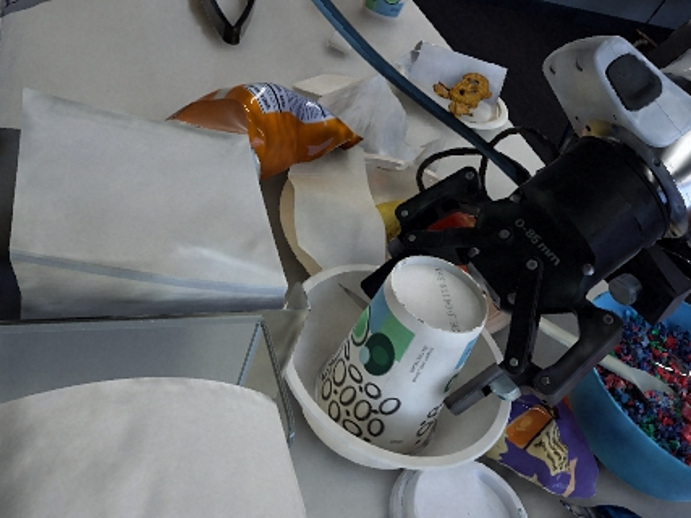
How much greater is the camera distance to the orange snack packet at x=309, y=128 than to the surface at x=487, y=243?
17.4 cm
Looking at this photo, is the surface at x=156, y=7 farther from the camera than the surface at x=428, y=297?
yes
I'd like to know which is nearer the camera: the surface at x=437, y=441 or the napkin at x=144, y=198.
the napkin at x=144, y=198
From the camera, how far is the surface at x=146, y=127?
36.1 cm
Straight-line distance, the surface at x=428, y=297 to the surface at x=437, y=441?
11.5 cm
How far does the camera sit from the surface at x=245, y=261?
32.3 cm
